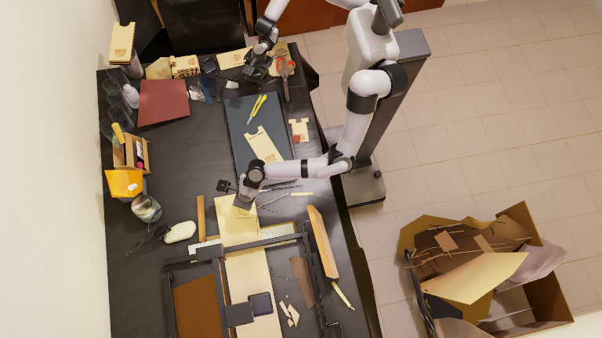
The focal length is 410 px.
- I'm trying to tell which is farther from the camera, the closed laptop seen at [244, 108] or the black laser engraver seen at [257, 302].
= closed laptop
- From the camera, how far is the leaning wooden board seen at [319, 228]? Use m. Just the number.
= 1.44
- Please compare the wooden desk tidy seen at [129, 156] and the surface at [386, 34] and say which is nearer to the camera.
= surface at [386, 34]
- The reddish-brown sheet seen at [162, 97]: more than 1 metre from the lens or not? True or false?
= True.
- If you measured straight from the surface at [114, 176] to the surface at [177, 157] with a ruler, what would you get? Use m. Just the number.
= 0.29
